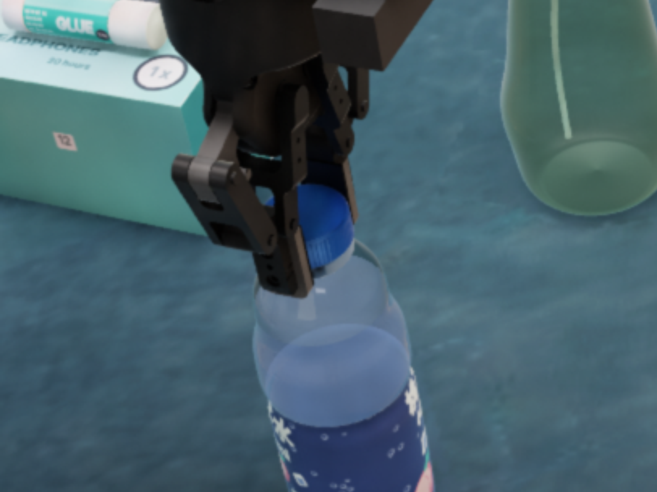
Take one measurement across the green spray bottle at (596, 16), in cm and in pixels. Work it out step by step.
Actual span ~ 7.7 cm
Opposite edges: (508, 16), (652, 16)
Span in the image = 652 - 508 = 144 px
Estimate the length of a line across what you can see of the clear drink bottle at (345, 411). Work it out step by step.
Actual span ~ 6.8 cm
Opposite edges: (273, 429), (418, 393)
Span in the image = sqrt((418 - 273)**2 + (429 - 393)**2) = 149 px
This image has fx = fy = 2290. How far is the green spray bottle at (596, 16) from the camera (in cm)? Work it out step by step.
Distance from the camera = focal length * actual span / span in the image = 2290 * 7.7 / 144 = 122.5 cm
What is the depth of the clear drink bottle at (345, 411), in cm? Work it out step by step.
Distance from the camera = focal length * actual span / span in the image = 2290 * 6.8 / 149 = 104.5 cm
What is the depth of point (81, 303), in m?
1.27
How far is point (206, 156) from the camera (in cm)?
89.3
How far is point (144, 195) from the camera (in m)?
1.29
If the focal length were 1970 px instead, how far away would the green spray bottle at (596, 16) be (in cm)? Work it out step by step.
Distance from the camera = focal length * actual span / span in the image = 1970 * 7.7 / 144 = 105.3 cm
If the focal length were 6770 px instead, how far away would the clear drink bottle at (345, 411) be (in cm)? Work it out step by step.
Distance from the camera = focal length * actual span / span in the image = 6770 * 6.8 / 149 = 309.0 cm
